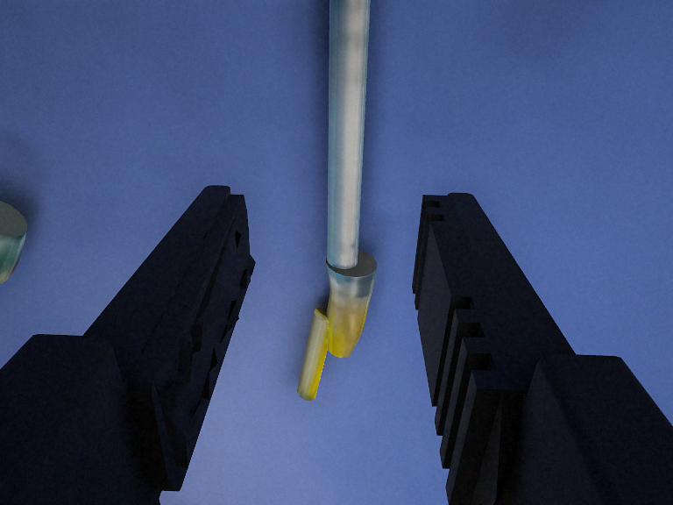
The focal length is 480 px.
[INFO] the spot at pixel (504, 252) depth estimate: 5.5 centimeters
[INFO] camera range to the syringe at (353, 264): 10.0 centimeters
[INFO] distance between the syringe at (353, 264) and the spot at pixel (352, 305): 0.9 centimeters
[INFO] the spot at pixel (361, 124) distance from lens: 8.5 centimeters
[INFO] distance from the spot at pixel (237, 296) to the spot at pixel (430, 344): 2.6 centimeters
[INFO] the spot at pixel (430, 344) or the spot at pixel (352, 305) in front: The spot at pixel (430, 344)
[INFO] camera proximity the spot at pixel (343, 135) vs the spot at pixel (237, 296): The spot at pixel (237, 296)
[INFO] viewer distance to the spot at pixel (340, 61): 7.9 centimeters
